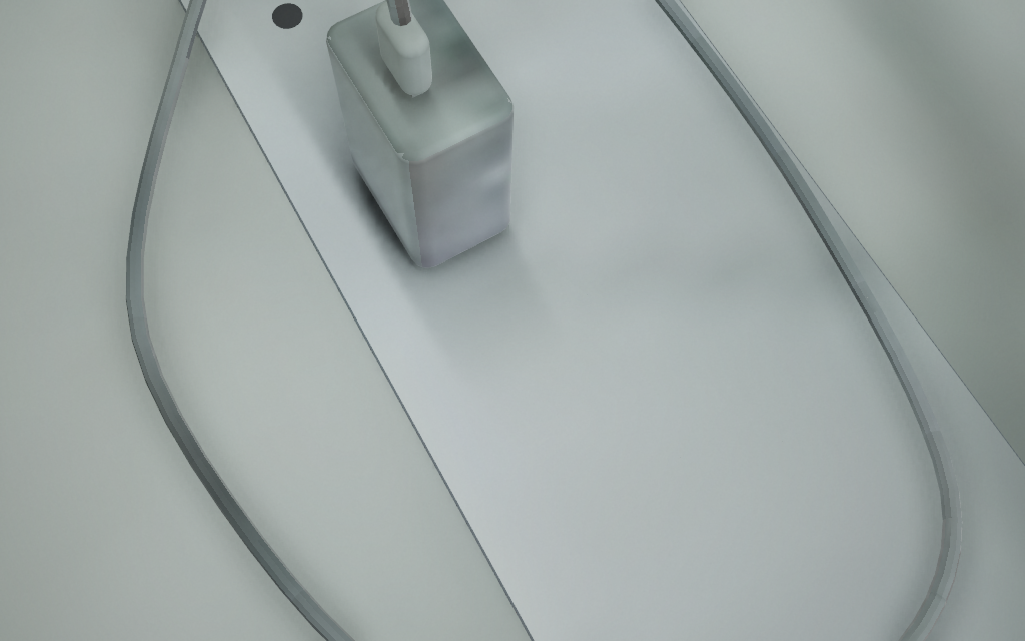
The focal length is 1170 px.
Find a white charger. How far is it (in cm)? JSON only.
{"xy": [424, 114], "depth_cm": 22.0}
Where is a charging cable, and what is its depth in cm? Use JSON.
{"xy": [288, 579], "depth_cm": 23.2}
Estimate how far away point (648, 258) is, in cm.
26.6
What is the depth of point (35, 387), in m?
0.25
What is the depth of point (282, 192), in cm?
27.3
